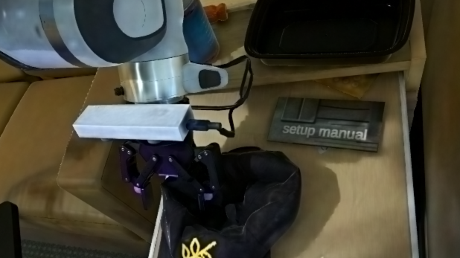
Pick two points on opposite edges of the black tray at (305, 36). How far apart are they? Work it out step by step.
Physical size ≈ 22.5 cm
Opposite edges: (248, 22), (413, 16)
Size in pixels = √((413 - 248)² + (22 - 16)²) = 165 px
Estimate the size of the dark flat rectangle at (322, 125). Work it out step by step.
Physical size ≈ 15.2 cm
Opposite edges: (270, 123), (380, 129)
Size in pixels = √((380 - 270)² + (129 - 123)²) = 110 px
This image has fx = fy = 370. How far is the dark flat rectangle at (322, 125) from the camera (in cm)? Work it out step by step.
Distance from the camera = focal length · physical size / size in pixels = 370 · 15.2 / 110 = 51.1 cm
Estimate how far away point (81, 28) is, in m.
0.318
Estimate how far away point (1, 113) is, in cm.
127.9
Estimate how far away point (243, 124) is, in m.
0.593
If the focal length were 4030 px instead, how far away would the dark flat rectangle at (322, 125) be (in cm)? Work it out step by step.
Distance from the camera = focal length · physical size / size in pixels = 4030 · 15.2 / 110 = 556.9 cm
